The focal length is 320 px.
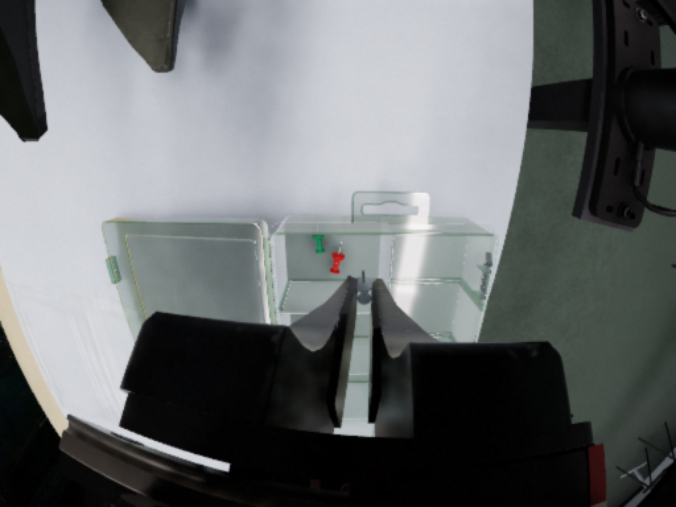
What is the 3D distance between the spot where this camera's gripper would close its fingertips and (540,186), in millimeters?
932

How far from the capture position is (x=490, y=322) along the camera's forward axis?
0.989 m

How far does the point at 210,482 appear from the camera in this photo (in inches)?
1.19

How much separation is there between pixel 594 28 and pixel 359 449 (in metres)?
0.313

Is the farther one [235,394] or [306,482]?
[306,482]

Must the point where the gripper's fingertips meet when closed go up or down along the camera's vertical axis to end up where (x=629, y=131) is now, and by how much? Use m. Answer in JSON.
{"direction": "up", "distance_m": 0.102}

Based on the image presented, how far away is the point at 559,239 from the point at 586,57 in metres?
0.625

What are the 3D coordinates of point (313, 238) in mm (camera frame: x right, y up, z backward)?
(-15, 9, -199)

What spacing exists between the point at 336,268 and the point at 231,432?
0.180 m

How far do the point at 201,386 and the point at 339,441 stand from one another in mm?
16

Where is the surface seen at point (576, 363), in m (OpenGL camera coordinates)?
(1.074, -0.497, -1.098)

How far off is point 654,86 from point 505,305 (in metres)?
0.964

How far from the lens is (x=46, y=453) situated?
89.3 cm

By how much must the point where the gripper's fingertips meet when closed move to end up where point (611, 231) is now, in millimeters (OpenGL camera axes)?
(1003, 91, -730)

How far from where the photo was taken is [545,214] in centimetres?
85.2

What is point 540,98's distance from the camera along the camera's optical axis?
269 mm

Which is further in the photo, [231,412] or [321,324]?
[321,324]

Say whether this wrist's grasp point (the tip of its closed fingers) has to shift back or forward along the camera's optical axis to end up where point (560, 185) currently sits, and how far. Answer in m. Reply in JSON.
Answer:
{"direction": "forward", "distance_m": 0.674}

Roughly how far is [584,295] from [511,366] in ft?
4.346

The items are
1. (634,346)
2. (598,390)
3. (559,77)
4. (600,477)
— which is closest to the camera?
(600,477)

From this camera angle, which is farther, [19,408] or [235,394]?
[19,408]

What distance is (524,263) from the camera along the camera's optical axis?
2.990 feet

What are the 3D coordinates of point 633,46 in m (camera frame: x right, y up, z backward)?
(0.236, 0.166, -0.136)

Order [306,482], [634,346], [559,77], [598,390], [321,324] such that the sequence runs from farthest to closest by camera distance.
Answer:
[598,390] > [634,346] > [559,77] > [321,324] > [306,482]

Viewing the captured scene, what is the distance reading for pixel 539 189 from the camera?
824mm

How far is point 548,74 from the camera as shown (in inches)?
27.35

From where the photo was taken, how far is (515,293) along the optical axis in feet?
3.120
